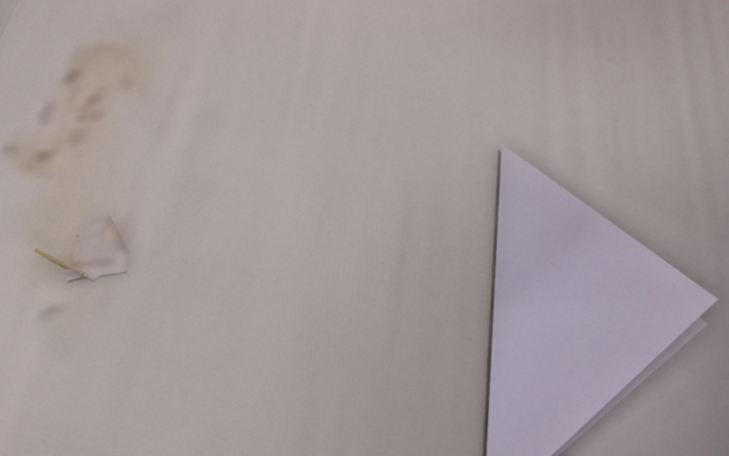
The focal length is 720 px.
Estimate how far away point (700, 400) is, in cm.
23.1
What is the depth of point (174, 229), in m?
0.287
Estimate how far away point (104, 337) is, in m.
0.266
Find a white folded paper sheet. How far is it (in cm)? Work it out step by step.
Pixel: (549, 300)
Endpoints: (494, 300), (706, 310)
Apparent size = sqrt((706 - 494)^2 + (310 - 300)^2) = 212 px
Real size ≈ 6.7 cm
Distance from the camera = focal length * real size / apparent size = 720 * 6.7 / 212 = 22.8 cm
